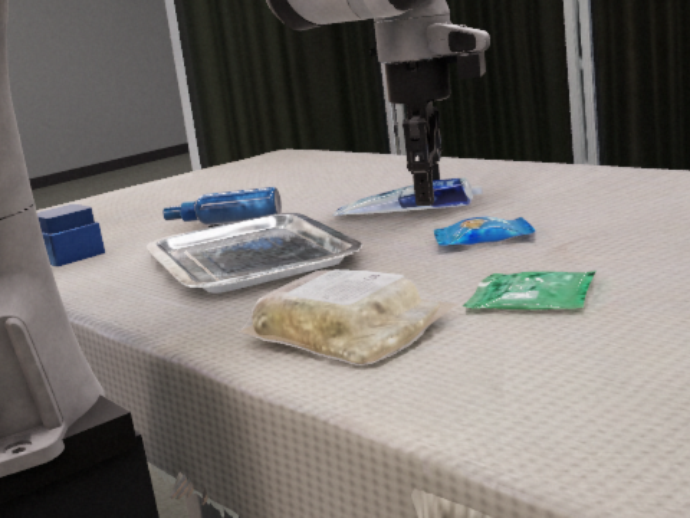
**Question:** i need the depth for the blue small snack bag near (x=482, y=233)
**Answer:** The camera is 0.950 m from the blue small snack bag near (x=482, y=233).

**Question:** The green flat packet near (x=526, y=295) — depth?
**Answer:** I'd say 0.752 m.

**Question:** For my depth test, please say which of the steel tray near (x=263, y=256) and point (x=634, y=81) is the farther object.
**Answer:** Farther: point (x=634, y=81)

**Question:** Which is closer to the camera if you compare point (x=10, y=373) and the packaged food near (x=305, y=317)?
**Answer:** Point (x=10, y=373) sits closer.

